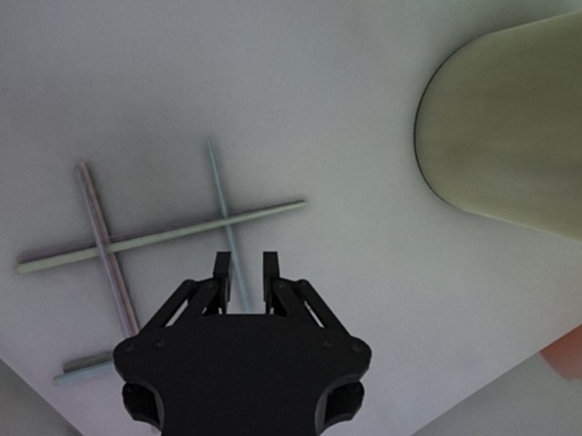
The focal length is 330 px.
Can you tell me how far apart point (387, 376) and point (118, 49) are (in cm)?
39.8

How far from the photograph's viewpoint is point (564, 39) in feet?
0.655

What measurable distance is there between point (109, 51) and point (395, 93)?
0.770ft

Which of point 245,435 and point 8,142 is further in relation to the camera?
point 8,142

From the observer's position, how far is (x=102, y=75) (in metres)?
0.230

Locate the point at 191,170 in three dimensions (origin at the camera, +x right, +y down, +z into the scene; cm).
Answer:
(-8.4, -4.1, 26.4)

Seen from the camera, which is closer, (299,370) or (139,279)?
(299,370)

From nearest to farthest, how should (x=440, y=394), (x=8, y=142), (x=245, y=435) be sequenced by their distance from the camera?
(x=245, y=435) < (x=8, y=142) < (x=440, y=394)

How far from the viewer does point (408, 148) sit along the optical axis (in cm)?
30.5

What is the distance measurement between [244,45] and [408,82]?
144mm

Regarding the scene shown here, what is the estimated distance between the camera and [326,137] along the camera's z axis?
0.284 metres

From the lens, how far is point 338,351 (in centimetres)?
11.9

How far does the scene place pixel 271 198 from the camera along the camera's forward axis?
28.7cm

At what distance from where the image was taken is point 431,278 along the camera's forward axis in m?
0.347

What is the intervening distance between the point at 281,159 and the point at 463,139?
136 millimetres

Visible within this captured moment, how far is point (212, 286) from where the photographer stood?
0.489 ft

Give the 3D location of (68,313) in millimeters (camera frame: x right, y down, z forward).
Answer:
(-196, 83, 271)
